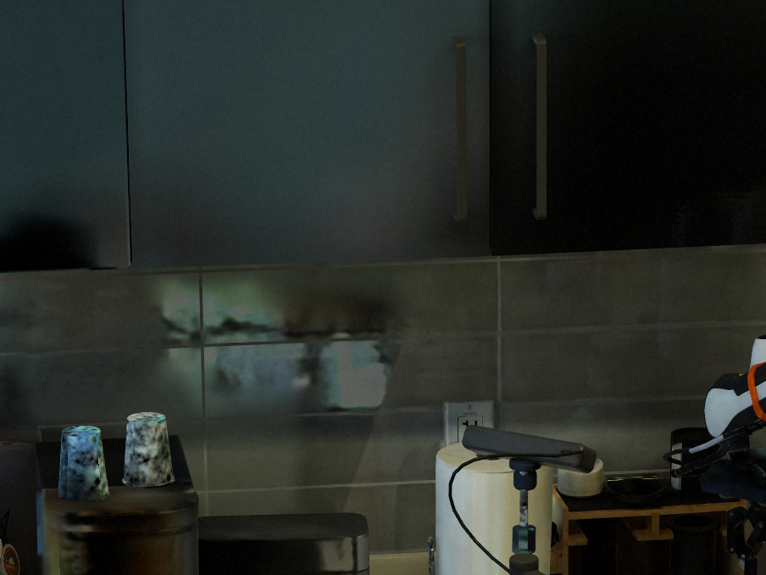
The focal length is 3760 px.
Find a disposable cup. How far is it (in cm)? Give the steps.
Position in the image: (150, 437)
Edge pixels: (148, 412), (148, 488)
Span in the image = 488 - 412 = 76 px
Real span ≈ 9.8 cm
Depth = focal length * real span / span in the image = 3760 * 9.8 / 76 = 484.8 cm
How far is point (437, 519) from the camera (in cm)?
485.6
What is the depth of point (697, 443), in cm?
508.6
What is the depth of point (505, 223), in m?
4.713
